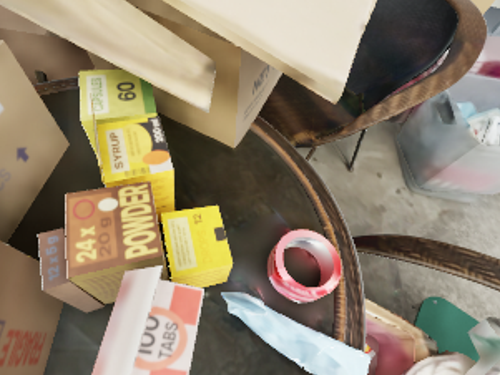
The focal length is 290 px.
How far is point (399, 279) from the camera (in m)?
1.218
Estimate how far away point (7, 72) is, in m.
0.376
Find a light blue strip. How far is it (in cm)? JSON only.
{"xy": [343, 364], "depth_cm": 38.3}
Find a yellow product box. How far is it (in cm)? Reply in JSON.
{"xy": [191, 259], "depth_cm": 36.8}
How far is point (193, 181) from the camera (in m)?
0.519
